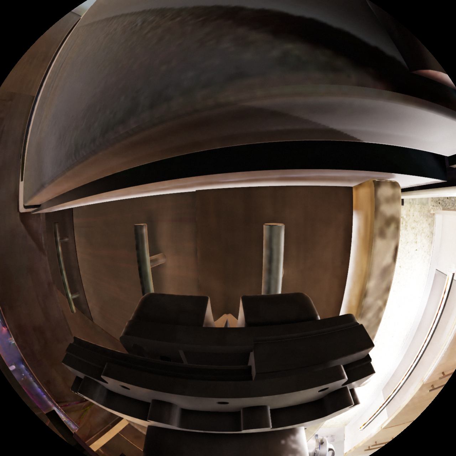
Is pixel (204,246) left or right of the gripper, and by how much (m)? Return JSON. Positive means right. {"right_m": -0.019}
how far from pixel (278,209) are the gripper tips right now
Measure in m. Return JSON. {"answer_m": 0.100}
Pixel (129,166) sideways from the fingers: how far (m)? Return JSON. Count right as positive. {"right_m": -0.064}
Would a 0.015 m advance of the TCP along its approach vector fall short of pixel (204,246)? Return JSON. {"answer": true}
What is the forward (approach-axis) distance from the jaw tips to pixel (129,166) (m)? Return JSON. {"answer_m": 0.008}
